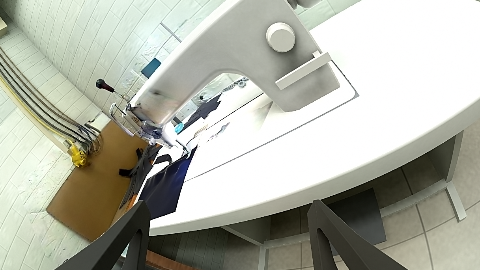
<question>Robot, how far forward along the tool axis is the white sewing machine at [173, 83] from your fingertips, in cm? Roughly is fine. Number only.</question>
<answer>28</answer>
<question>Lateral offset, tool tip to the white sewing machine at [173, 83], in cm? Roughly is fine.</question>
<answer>left: 10</answer>
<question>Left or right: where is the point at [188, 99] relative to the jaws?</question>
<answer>left</answer>
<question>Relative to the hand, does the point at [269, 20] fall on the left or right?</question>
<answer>right</answer>
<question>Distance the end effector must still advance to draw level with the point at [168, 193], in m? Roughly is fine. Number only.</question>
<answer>0.25</answer>
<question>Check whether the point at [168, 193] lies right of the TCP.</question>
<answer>No</answer>
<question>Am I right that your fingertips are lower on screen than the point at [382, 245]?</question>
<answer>No</answer>
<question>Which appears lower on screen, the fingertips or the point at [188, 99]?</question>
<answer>The fingertips</answer>
